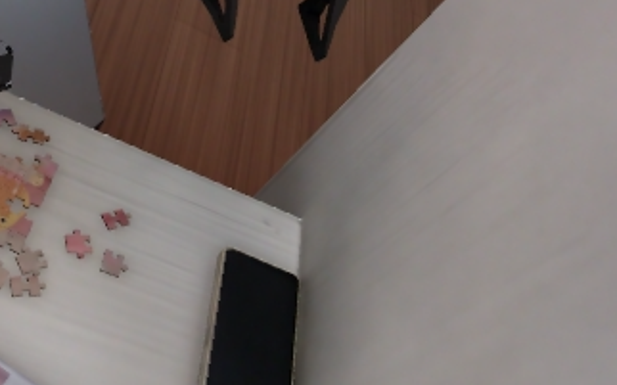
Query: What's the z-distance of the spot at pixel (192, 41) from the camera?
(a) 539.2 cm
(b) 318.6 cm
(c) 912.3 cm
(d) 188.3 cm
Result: d
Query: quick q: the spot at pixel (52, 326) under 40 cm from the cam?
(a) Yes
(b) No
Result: b
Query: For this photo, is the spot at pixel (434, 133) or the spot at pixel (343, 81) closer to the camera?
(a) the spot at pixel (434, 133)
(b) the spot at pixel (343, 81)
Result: a
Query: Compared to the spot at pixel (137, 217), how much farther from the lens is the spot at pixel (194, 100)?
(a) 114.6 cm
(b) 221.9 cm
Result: a
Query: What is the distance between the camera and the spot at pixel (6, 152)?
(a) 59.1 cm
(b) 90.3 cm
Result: a
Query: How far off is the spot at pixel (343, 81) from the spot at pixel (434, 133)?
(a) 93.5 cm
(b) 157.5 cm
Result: b
